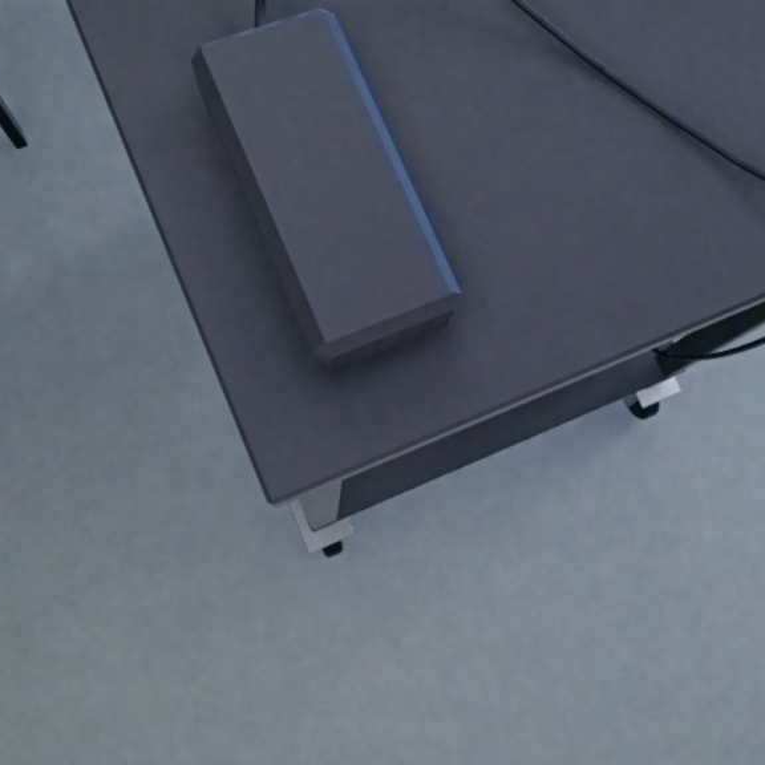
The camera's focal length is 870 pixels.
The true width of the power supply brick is 6.3 centimetres.
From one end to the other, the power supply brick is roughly 14.1 centimetres.
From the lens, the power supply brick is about 34.6 centimetres away.
